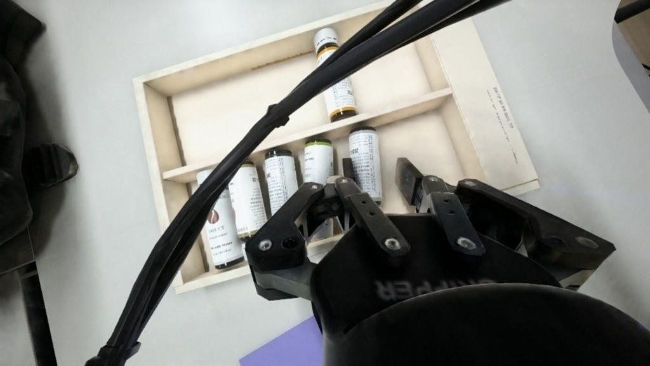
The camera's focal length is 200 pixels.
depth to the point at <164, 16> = 20.7 cm
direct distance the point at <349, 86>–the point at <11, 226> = 29.8 cm
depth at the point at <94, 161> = 19.3 cm
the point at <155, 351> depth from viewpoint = 17.4 cm
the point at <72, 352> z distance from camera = 17.6 cm
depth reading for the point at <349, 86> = 16.8 cm
